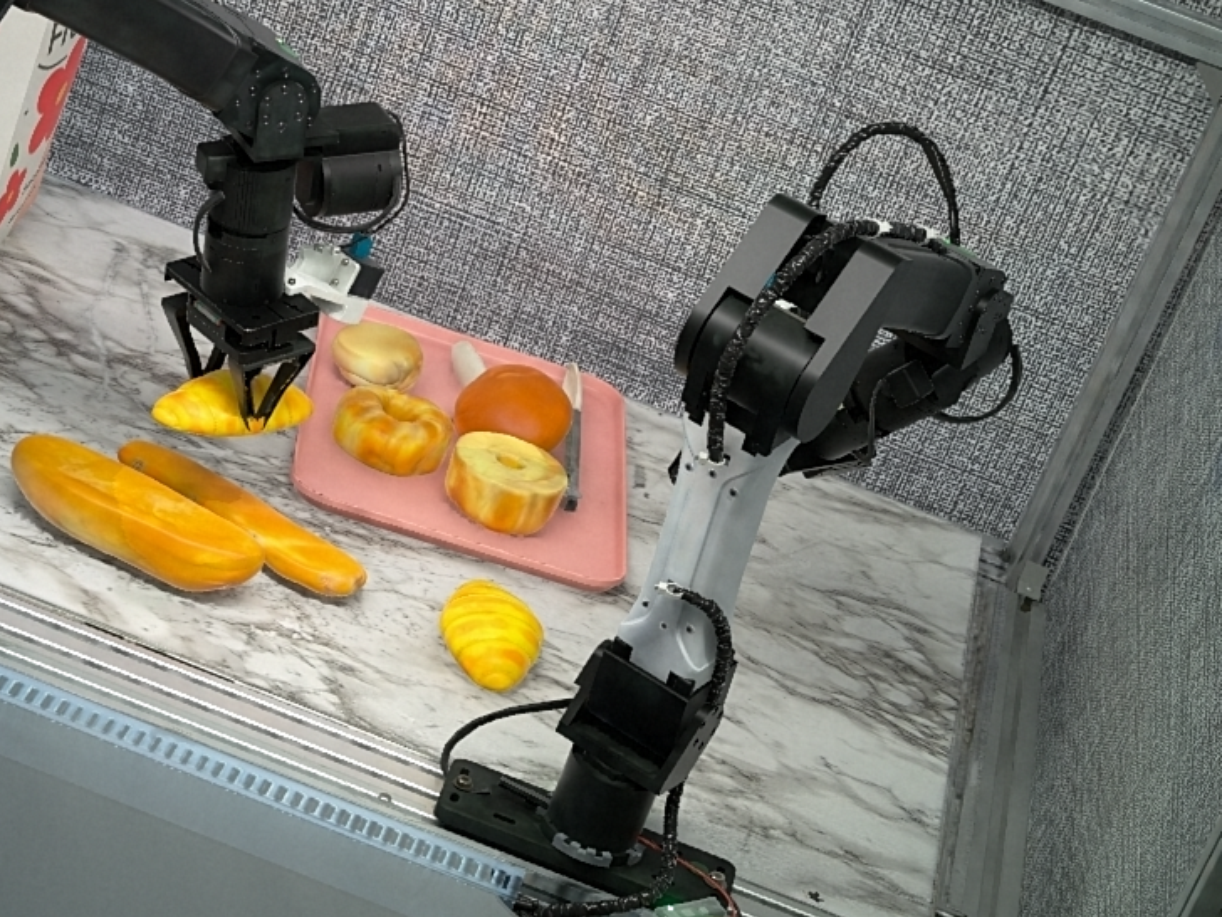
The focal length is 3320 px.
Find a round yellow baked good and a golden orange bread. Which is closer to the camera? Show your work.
Round yellow baked good: at (504, 466), depth ≈ 254.2 cm
Golden orange bread: at (88, 501), depth ≈ 230.2 cm
Depths: 230.2 < 254.2
Closer: golden orange bread
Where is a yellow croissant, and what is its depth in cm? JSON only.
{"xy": [197, 403], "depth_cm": 229.6}
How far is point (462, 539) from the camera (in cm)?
248.8
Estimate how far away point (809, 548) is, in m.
2.702
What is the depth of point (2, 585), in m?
2.254
